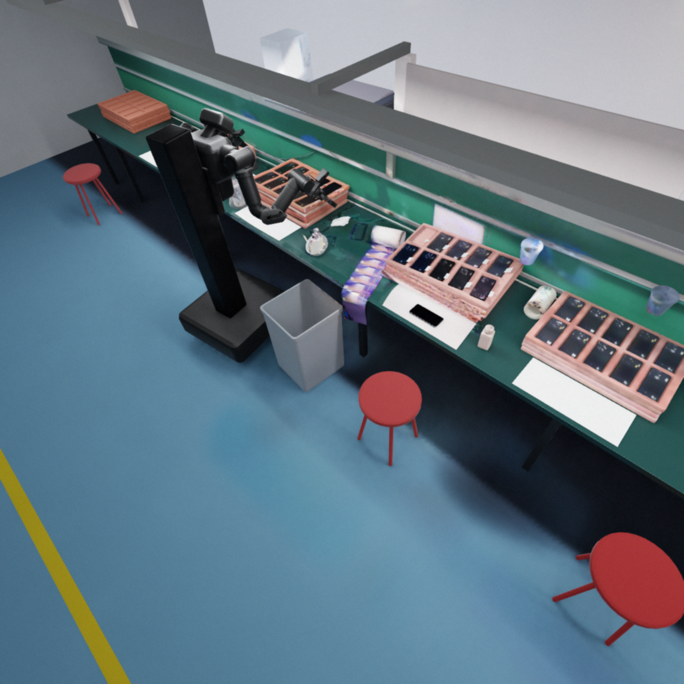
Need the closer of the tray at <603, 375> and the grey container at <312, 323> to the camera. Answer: The tray
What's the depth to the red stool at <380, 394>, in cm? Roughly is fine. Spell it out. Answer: Two hundred seventeen centimetres
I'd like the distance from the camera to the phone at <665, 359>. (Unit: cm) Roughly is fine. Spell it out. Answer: One hundred seventy-six centimetres
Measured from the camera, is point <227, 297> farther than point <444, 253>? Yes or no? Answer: Yes
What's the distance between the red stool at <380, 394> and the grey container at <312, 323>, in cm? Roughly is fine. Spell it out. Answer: Ninety-two centimetres
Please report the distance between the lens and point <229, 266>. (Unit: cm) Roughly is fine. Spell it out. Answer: Two hundred sixty-four centimetres
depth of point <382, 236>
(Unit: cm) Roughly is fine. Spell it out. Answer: Two hundred forty-two centimetres
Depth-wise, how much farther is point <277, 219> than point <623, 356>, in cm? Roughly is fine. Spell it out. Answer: Fifty-two centimetres
